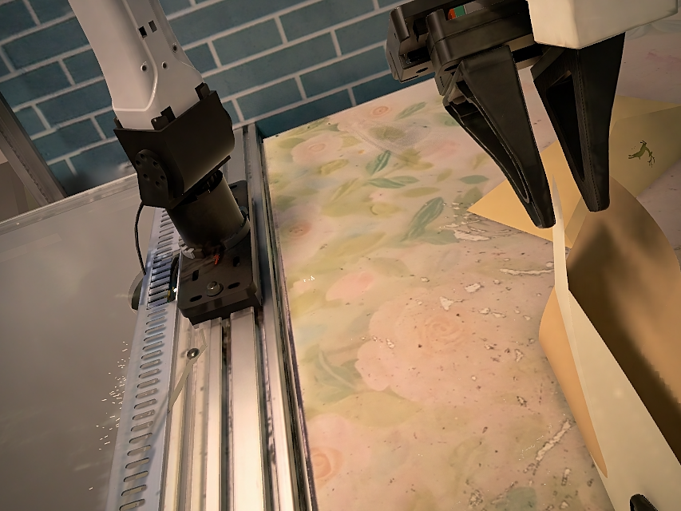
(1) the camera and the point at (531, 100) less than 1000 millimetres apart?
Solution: Yes.
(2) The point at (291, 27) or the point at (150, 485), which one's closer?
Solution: The point at (150, 485).
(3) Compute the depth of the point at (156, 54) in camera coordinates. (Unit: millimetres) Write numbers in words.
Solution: Four hundred seventy-two millimetres.
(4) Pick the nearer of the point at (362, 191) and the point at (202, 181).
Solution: The point at (202, 181).
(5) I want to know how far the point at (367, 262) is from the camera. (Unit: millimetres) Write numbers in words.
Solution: Five hundred fifty-one millimetres.
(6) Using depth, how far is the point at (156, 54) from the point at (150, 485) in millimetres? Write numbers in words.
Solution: Three hundred eleven millimetres.
